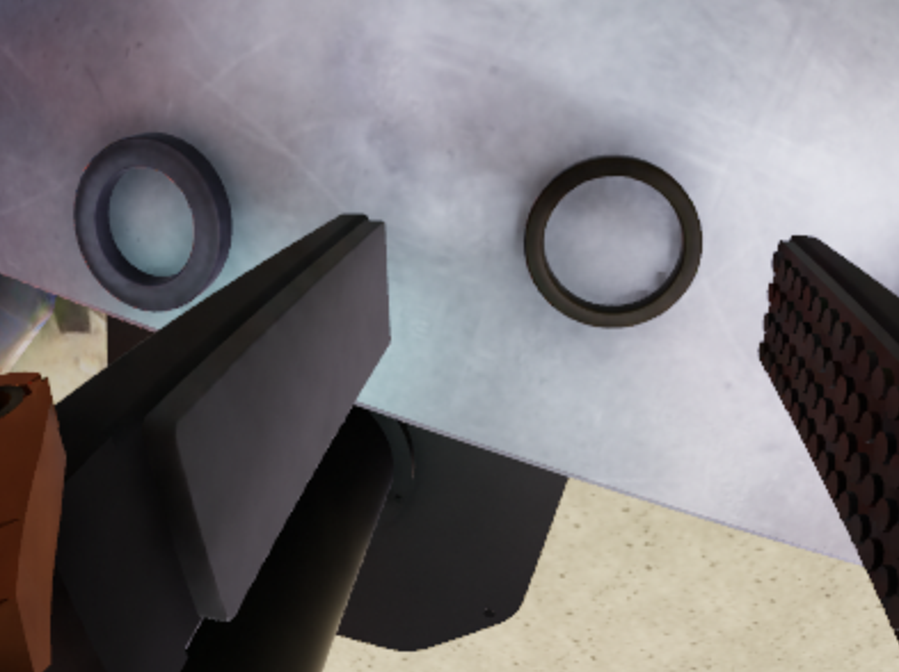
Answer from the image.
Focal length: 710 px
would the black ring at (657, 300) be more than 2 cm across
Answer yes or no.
Yes.
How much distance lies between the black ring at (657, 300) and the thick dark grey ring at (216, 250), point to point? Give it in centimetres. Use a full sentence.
From the black ring at (657, 300) to the thick dark grey ring at (216, 250) it is 9.4 cm.
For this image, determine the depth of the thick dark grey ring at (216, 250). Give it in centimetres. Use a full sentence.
The z-distance from the camera to the thick dark grey ring at (216, 250) is 13.8 cm.
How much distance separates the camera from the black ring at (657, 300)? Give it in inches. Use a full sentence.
From the lens, the black ring at (657, 300) is about 5.6 in away.
